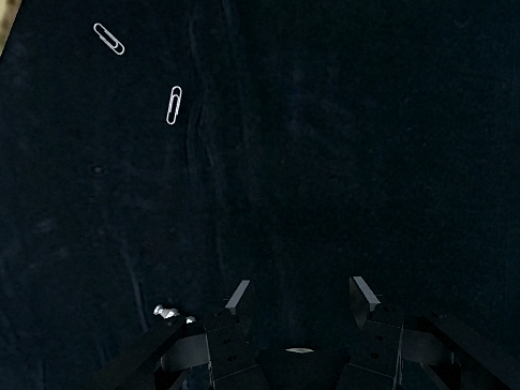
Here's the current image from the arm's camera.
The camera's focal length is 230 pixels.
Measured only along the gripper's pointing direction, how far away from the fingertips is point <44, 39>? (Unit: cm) Approx. 4.3 centimetres.
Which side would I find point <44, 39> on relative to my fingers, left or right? Should be left.
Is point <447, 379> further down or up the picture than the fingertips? In the picture, point <447, 379> appears further down.
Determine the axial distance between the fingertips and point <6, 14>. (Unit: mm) 39 millimetres.
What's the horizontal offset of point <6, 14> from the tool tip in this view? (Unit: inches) Best guess: 8.6 inches to the left.
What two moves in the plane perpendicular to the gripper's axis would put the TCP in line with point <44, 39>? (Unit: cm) It's 19.6 centimetres to the left and 18.1 centimetres up.
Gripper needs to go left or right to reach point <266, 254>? Point <266, 254>? left.
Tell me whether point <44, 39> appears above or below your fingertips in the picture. Point <44, 39> appears above the fingertips in the picture.
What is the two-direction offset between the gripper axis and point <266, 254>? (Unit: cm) The in-plane displacement from the gripper axis to point <266, 254> amounts to 2.8 centimetres to the left and 1.5 centimetres up.
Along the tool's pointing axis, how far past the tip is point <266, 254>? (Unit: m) Looks like 0.037 metres.
